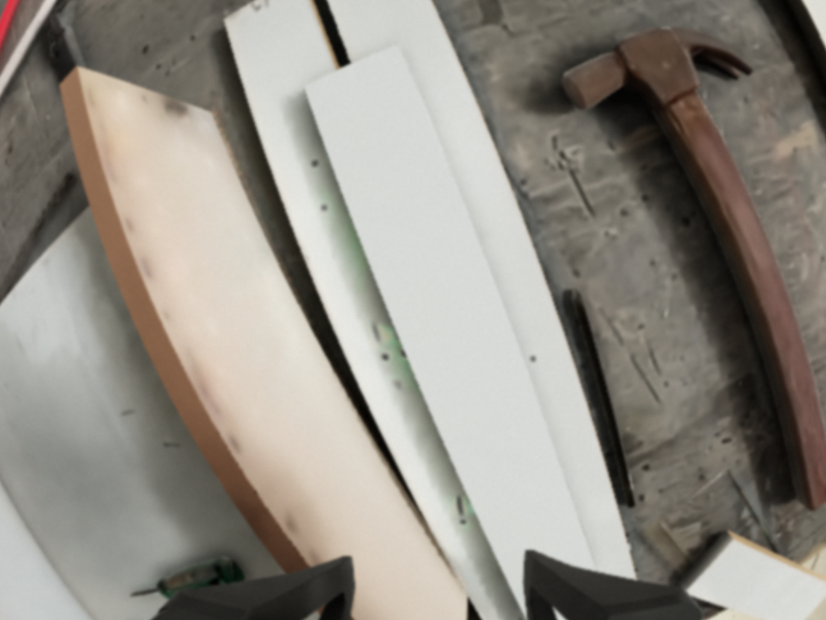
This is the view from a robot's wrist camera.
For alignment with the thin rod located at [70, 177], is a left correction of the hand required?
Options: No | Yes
Yes
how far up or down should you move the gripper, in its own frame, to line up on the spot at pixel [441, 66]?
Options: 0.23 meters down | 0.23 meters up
0.23 meters up
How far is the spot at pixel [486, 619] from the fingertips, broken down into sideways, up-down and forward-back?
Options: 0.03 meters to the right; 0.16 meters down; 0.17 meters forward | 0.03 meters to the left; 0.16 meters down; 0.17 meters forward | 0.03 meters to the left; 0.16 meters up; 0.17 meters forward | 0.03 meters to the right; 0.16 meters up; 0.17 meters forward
0.03 meters to the right; 0.16 meters down; 0.17 meters forward
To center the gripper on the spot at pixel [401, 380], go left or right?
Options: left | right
left
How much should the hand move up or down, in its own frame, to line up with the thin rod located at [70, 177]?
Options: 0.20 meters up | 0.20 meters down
0.20 meters up
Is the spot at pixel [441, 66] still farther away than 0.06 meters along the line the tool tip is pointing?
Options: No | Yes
Yes
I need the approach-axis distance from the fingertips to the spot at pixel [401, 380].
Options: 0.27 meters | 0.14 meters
0.14 meters
